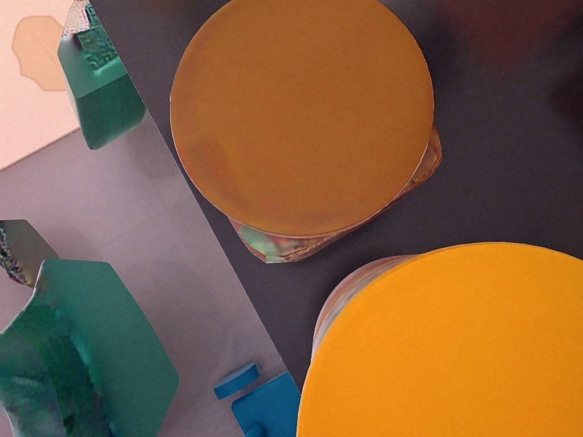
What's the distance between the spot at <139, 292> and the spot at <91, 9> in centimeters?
57.2 cm
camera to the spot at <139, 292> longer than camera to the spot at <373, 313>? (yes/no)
yes
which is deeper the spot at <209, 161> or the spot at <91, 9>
the spot at <91, 9>
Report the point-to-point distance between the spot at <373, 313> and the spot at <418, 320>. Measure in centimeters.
1.1 cm
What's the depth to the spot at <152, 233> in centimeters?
103.1 cm
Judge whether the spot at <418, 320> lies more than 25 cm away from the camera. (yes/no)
no
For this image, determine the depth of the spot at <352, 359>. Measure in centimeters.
11.5 cm
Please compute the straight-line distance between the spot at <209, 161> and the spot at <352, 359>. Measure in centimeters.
6.9 cm
